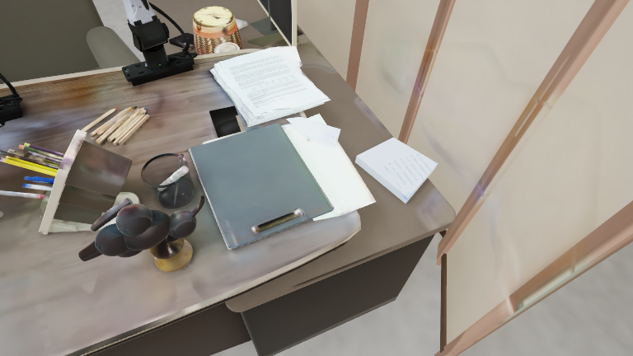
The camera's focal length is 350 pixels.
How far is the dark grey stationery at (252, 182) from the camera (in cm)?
80.1
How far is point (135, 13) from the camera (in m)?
0.879
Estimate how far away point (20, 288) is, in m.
0.631
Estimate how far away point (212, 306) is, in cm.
66.4
